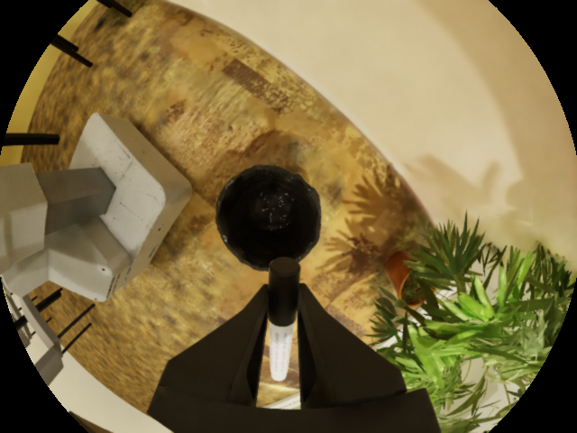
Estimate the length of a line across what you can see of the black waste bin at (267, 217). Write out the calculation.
True size: about 27.3 cm
Edge pixels: (230, 178), (307, 254)
Size in the image = sqrt((307 - 230)^2 + (254 - 178)^2) = 108 px
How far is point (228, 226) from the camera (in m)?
0.534
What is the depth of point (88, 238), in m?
0.405
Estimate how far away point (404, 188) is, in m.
0.744
